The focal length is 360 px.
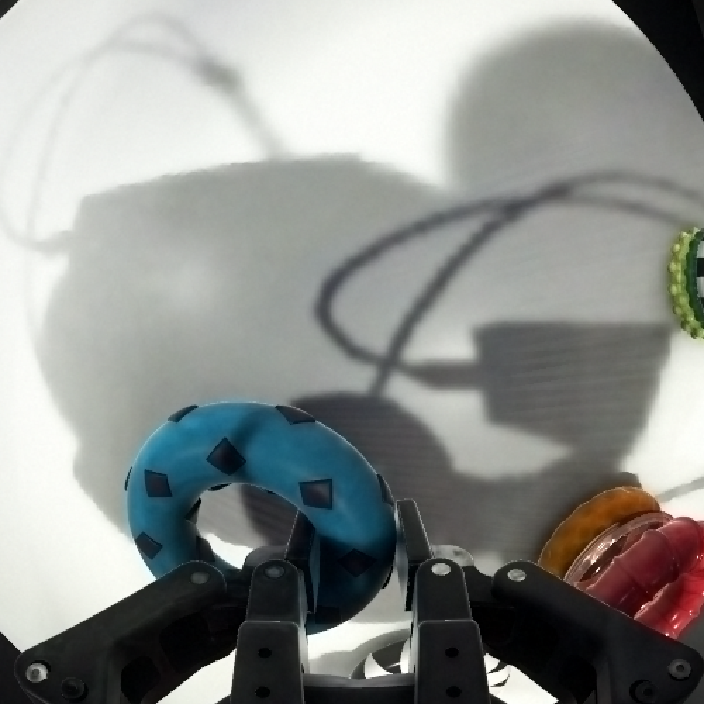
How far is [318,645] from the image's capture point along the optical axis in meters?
0.172

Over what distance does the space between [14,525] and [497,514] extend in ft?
1.139

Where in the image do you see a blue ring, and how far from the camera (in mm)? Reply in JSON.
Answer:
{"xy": [347, 524], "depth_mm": 95}

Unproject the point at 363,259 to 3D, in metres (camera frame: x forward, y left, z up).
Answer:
(0.149, -0.005, 0.039)

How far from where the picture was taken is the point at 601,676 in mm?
38

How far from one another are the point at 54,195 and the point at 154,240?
90 millimetres

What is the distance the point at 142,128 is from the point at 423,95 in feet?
0.475

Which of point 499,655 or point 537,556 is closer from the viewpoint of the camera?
point 499,655

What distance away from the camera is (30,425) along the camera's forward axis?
0.164 m

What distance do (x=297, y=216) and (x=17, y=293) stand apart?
0.186 meters

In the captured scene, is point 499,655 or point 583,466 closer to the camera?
point 499,655

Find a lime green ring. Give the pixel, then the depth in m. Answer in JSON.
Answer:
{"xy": [675, 290], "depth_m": 0.139}

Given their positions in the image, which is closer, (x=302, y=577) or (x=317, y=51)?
(x=302, y=577)

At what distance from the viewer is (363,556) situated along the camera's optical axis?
0.314 ft

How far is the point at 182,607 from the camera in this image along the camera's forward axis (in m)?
0.061

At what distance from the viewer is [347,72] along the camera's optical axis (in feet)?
0.458

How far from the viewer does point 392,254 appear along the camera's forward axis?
148 millimetres

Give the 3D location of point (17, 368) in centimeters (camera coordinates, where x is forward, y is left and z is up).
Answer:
(16.1, 21.2, -1.0)

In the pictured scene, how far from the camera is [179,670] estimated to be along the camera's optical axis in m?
0.057
